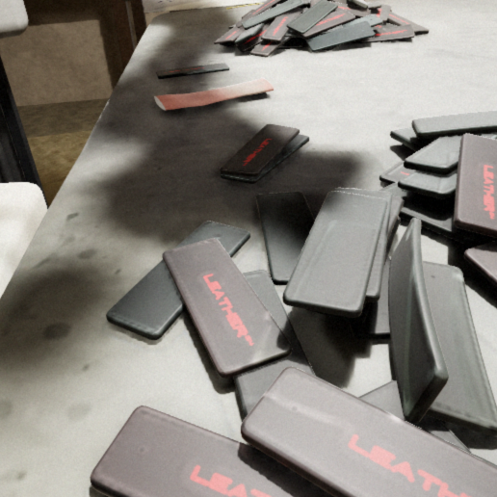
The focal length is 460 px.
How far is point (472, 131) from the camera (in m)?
0.211
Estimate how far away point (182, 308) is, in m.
0.153
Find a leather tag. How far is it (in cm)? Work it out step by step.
Pixel: (228, 302)
Edges: (192, 320), (254, 290)
Span in pixels = sqrt((254 - 192)^2 + (320 - 290)^2) = 69 px
Actual span: about 2.3 cm
Depth = focal length * actual span / span in pixels = 460 * 2.3 / 69 = 15.3 cm
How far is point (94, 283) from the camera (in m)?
0.172
